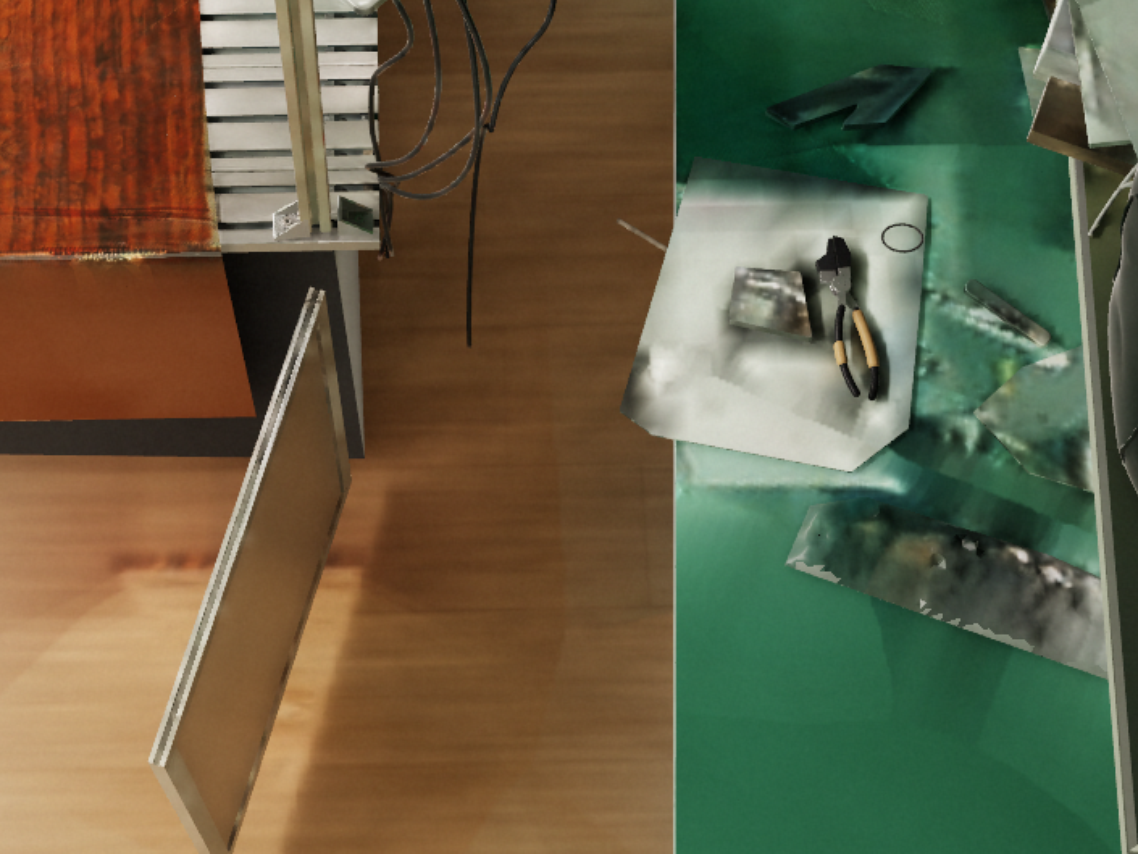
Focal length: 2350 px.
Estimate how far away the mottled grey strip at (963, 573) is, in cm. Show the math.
Physical size ~ 9.3 cm
Endpoints: (946, 622), (978, 533)
Size in pixels = sqrt((978 - 946)**2 + (622 - 533)**2) = 95 px
Distance = focal length * physical size / size in pixels = 2350 * 9.3 / 95 = 230.1 cm
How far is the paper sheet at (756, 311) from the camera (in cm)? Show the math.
Physical size ~ 25.8 cm
Endpoints: (653, 294), (916, 338)
Size in pixels = sqrt((916 - 653)**2 + (338 - 294)**2) = 267 px
Distance = focal length * physical size / size in pixels = 2350 * 25.8 / 267 = 227.1 cm
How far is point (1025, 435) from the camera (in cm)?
224.7
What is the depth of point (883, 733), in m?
2.126
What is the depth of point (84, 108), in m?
2.401
